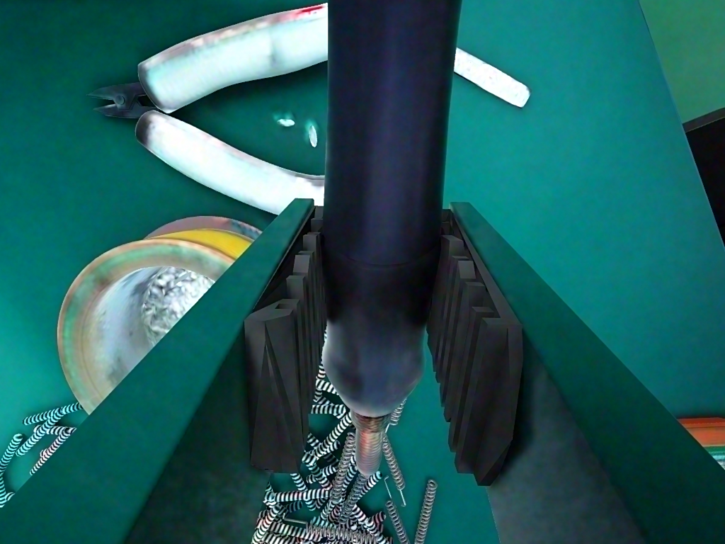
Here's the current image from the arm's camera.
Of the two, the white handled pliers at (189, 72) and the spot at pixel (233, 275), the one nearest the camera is the spot at pixel (233, 275).
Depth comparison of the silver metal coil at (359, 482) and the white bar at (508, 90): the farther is the silver metal coil.
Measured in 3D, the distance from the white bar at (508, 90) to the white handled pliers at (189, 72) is 0.14 metres.
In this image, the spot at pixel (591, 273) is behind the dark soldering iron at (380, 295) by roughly 0.12 metres.
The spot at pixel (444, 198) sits 0.18 metres from the camera.
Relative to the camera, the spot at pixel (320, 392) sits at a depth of 0.20 metres.
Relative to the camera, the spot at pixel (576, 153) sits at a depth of 0.17 metres.
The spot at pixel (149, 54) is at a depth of 0.17 metres.
